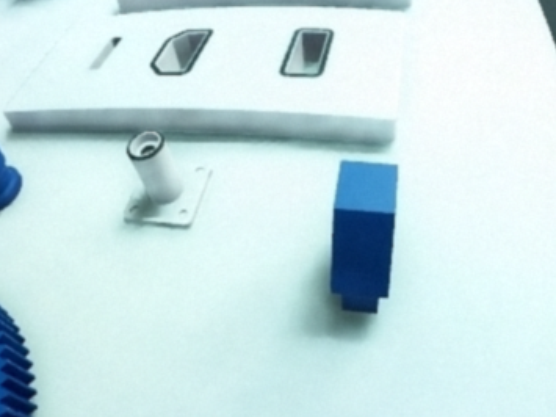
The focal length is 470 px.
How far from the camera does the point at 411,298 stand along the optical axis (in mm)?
85

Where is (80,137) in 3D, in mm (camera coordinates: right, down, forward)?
(-57, -21, 127)

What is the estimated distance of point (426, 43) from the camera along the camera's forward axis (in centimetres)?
13.3

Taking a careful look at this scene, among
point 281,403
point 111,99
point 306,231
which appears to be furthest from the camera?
point 111,99

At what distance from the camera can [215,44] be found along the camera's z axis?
12.9 centimetres

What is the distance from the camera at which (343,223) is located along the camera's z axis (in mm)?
69

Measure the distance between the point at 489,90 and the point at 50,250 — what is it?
0.120 metres

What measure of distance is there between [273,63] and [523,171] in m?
0.068

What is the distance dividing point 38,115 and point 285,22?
7.7 cm

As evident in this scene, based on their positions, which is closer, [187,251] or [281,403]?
[281,403]

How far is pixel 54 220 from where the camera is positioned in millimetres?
109

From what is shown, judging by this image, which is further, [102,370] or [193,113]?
[193,113]

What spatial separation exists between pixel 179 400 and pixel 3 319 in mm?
43

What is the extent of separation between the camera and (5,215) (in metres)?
0.113

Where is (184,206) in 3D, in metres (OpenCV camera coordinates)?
(-0.021, -0.001, 0.103)

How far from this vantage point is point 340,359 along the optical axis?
0.262 feet

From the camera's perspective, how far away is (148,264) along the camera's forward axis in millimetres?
98
